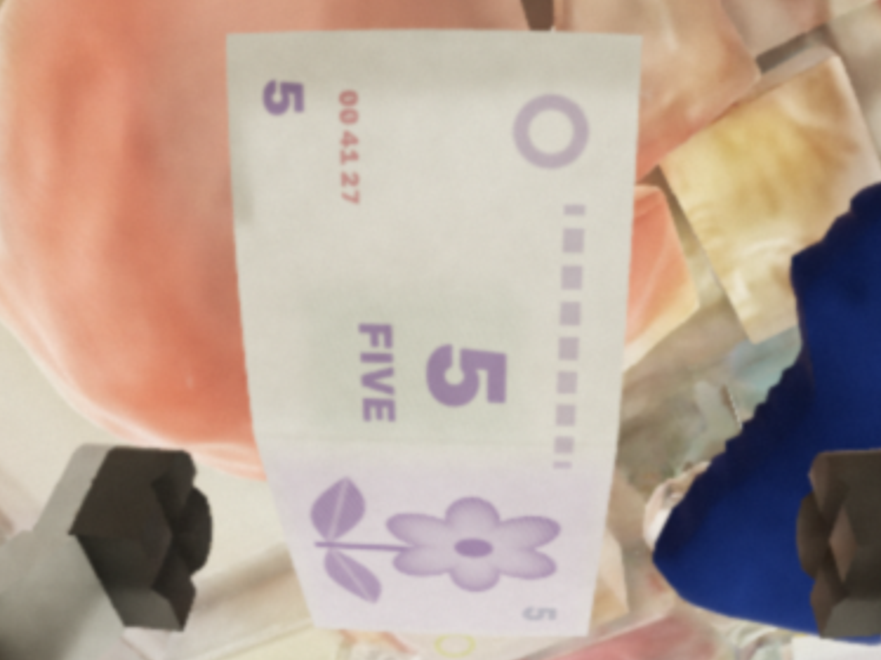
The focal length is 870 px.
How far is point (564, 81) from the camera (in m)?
0.126
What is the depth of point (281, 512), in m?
0.158
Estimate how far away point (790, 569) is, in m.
0.145
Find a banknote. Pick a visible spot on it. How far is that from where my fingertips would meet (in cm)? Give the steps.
Where the fingertips would meet: at (499, 486), depth: about 10.6 cm
Banknote: at (502, 274), depth: about 13.5 cm
Ahead = object depth - fingertip depth = 13.5 - 10.6 = 2.9 cm
Right of the fingertips: about -0.1 cm
Down from the fingertips: about -2.7 cm
Distance = sqrt(ahead^2 + right^2 + down^2) = sqrt(2.9^2 + (-0.1)^2 + (-2.7)^2) = 4.0 cm
